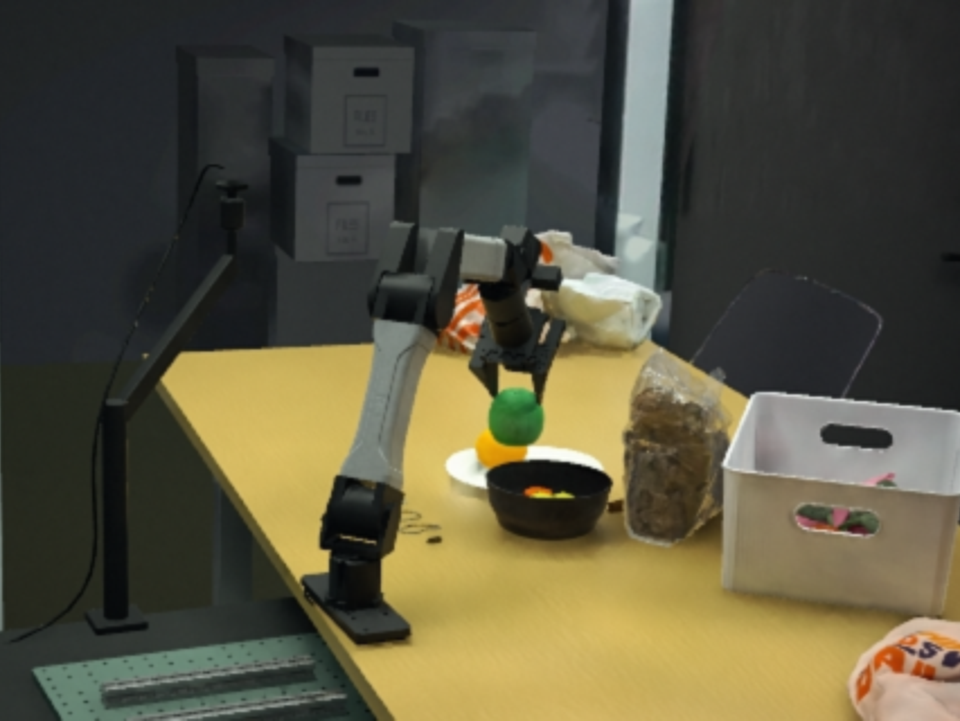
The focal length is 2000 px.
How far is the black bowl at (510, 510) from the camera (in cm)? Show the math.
True size ≈ 15.7 cm
Edges: (489, 500), (608, 500)
Size in pixels = 608 - 489 = 119 px
Depth = focal length · true size / size in pixels = 2000 · 15.7 / 119 = 263.9 cm
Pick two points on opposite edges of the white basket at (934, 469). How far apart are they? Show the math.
True size ≈ 27.9 cm
Edges: (723, 486), (959, 516)
Size in pixels = √((959 - 723)² + (516 - 486)²) = 238 px
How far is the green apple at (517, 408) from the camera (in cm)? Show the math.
True size ≈ 8.4 cm
Edges: (517, 387), (517, 445)
Size in pixels = 445 - 387 = 58 px
Depth = focal length · true size / size in pixels = 2000 · 8.4 / 58 = 289.7 cm
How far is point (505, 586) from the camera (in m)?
2.483
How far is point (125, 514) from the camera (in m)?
2.565
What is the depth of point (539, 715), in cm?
212.0
